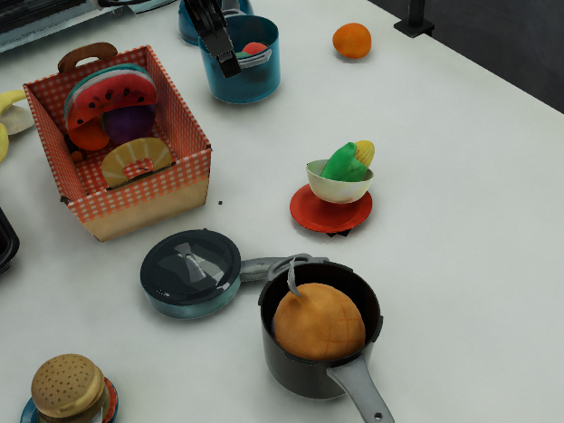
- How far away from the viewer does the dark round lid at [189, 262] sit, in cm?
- 88.1 centimetres
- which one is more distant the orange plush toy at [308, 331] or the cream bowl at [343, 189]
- the cream bowl
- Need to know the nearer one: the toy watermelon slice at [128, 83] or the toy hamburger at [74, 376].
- the toy hamburger
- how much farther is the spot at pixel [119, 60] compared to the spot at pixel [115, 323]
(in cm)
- 21.2 centimetres
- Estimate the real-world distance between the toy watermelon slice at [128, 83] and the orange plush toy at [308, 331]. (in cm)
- 46.1 centimetres
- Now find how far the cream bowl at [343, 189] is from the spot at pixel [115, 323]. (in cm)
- 29.8 centimetres
